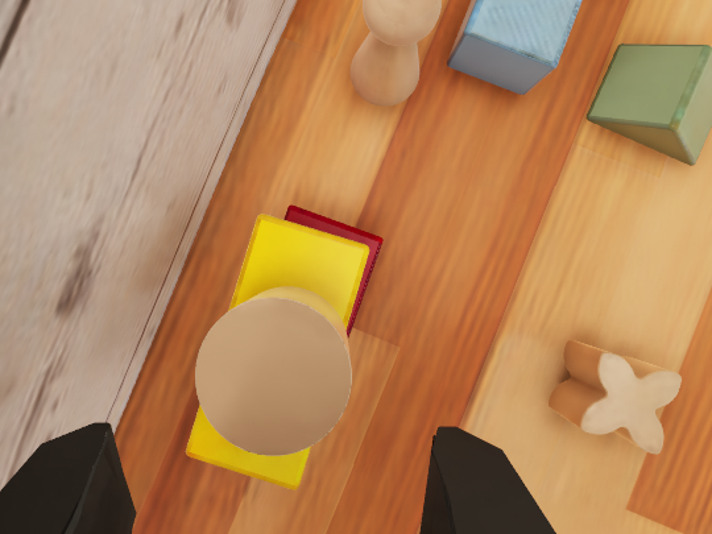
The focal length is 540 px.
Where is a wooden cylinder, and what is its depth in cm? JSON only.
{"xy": [252, 392], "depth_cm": 9.8}
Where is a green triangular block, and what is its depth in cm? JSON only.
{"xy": [686, 102], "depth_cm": 16.8}
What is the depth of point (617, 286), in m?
0.185
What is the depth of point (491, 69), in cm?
17.7
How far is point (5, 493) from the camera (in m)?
0.077
